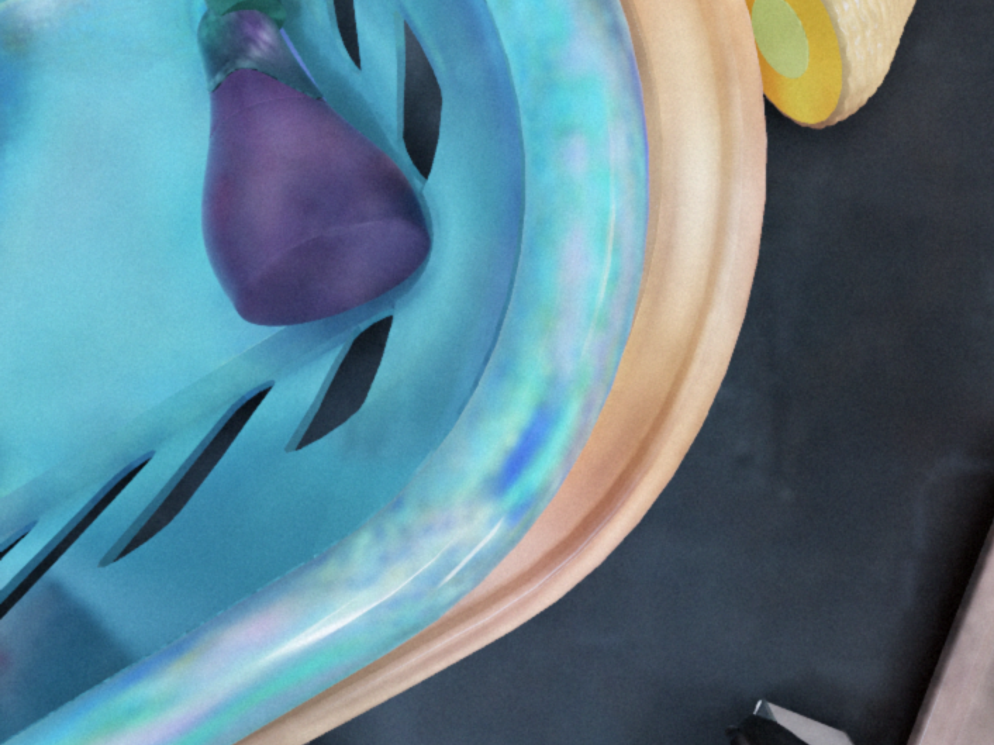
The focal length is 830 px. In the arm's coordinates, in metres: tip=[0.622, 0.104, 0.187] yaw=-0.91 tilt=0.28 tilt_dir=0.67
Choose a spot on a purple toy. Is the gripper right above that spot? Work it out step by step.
Purple toy: pixel (331, 216)
Where the gripper would land: (531, 539)
Error right in the image ≈ -0.035 m
Error up in the image ≈ 0.074 m
Image right, in the arm's axes = (cos(yaw), sin(yaw)) = (cos(-0.91), sin(-0.91)) = (0.614, -0.790)
Image up, in the arm's axes = (-sin(yaw), cos(yaw)) = (0.790, 0.614)
Move = error right * image right + error up * image up = -0.035 * (0.614, -0.790) + 0.074 * (0.790, 0.614) = (0.037, 0.073) m
Goal = tip + move = (0.622, 0.104) + (0.037, 0.073) = (0.659, 0.177) m
Length of the move = sqrt(0.037^2 + 0.073^2) = 0.082 m
Lined up (within 0.02 m)? 0.082 >= 0.02, so no
